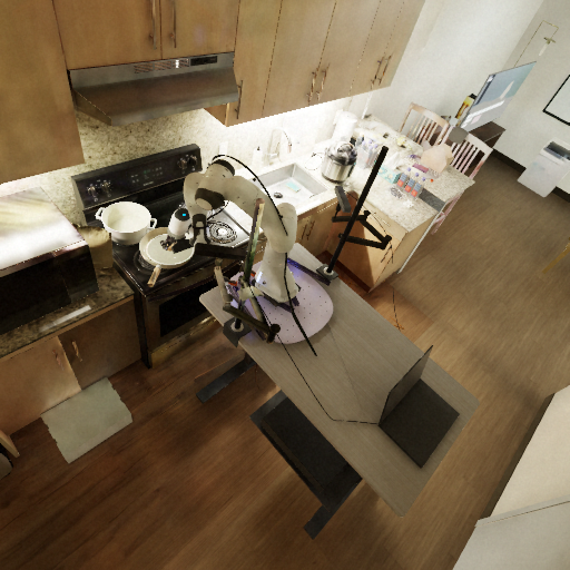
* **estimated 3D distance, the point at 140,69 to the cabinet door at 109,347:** 147 cm
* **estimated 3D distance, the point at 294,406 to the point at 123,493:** 107 cm
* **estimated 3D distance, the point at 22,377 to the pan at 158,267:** 84 cm
